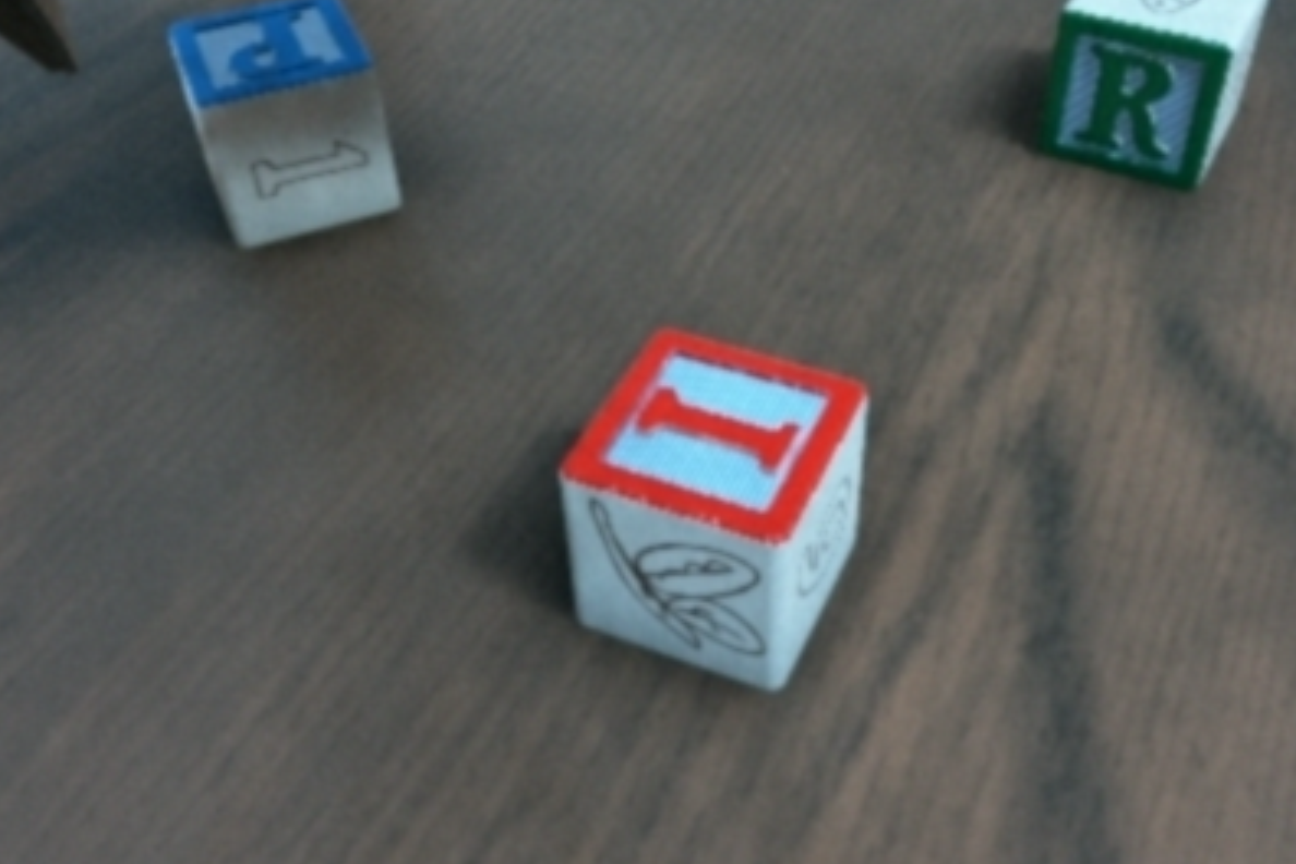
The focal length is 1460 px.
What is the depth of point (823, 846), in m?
0.176
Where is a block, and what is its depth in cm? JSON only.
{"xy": [1153, 122], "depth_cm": 26.2}
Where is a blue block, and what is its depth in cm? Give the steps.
Location: (256, 76)
Edge pixels: (260, 6), (318, 229)
Size in pixels = sqrt((318 - 260)**2 + (229 - 6)**2) = 230 px
Physical size ~ 4.1 cm
Depth = focal length * physical size / size in pixels = 1460 * 4.1 / 230 = 26.0 cm
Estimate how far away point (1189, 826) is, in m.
0.177
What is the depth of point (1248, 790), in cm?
18.0
